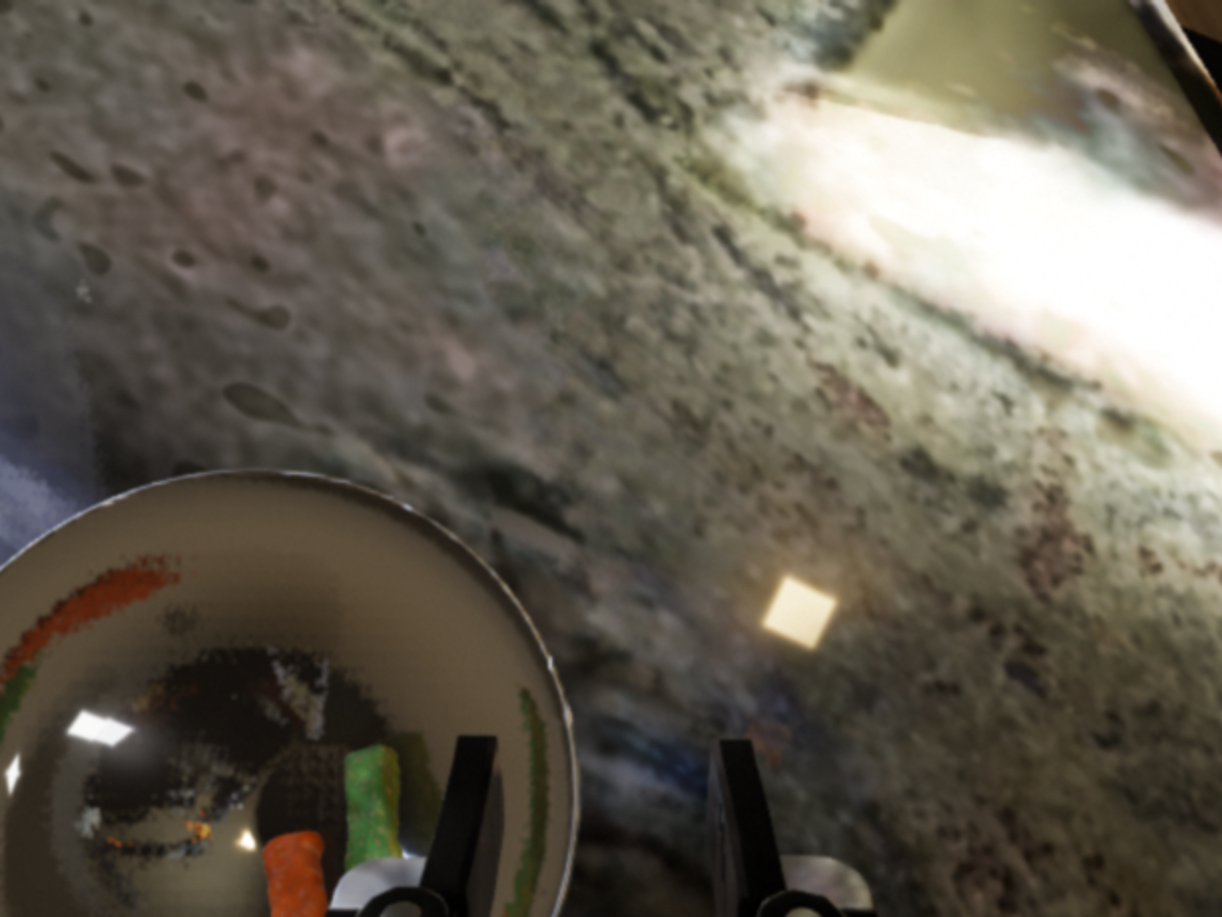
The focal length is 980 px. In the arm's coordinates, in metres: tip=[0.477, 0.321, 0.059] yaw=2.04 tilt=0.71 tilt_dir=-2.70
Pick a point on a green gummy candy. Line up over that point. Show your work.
Green gummy candy: at (375, 776)
Spot straight below the gripper: (603, 797)
Error right in the image ~ -0.052 m
Error up in the image ~ 0.004 m
Image right, in the arm's axes = (cos(yaw), sin(yaw)) = (cos(2.04), sin(2.04)) = (-0.452, 0.892)
Image up, in the arm's axes = (-sin(yaw), cos(yaw)) = (-0.892, -0.452)
Move = error right * image right + error up * image up = -0.052 * (-0.452, 0.892) + 0.004 * (-0.892, -0.452) = (0.020, -0.048) m
New position = tip + move = (0.477, 0.321) + (0.020, -0.048) = (0.497, 0.273) m
Length of the move = sqrt(0.020**2 + (-0.048)**2) = 0.052 m
Lined up before moving (within 0.02 m)? 0.052 >= 0.02, so no
